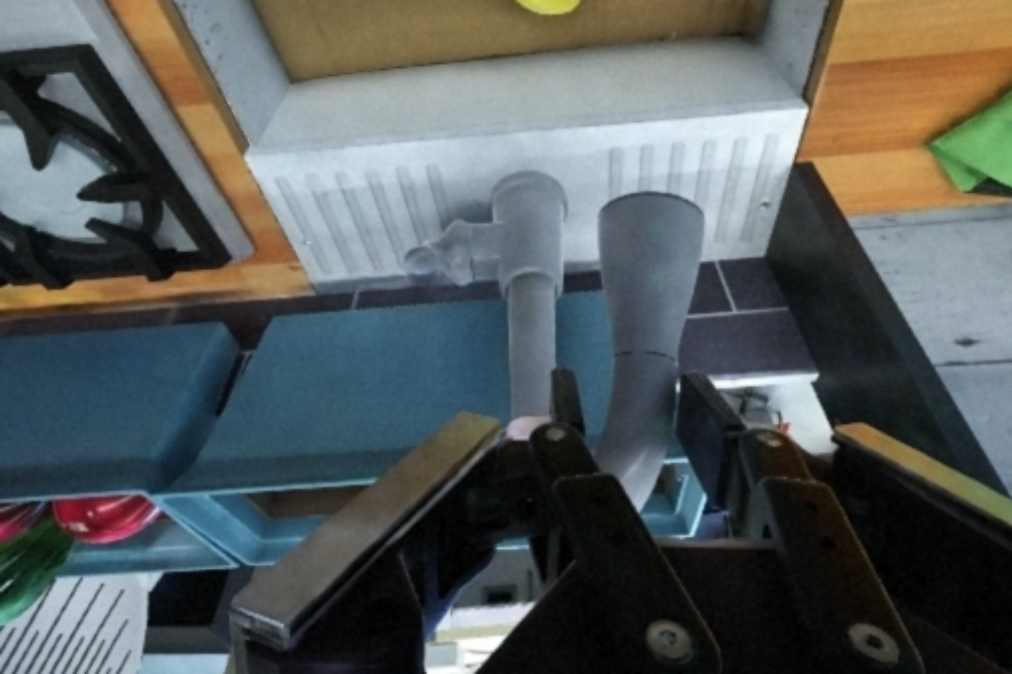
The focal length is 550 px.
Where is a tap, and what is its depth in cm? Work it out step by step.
Pixel: (638, 272)
Opposite edges: (647, 500), (652, 191)
Apparent size = √((652 - 647)² + (500 - 191)²) = 309 px
Real size ≈ 9.6 cm
Depth = focal length × real size / apparent size = 550 × 9.6 / 309 = 17.1 cm
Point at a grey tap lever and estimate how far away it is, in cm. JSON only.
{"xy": [417, 262], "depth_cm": 25.7}
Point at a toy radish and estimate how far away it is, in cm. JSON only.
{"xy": [37, 578], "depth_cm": 28.6}
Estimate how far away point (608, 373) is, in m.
0.293
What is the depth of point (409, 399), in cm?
29.1
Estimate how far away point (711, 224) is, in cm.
36.9
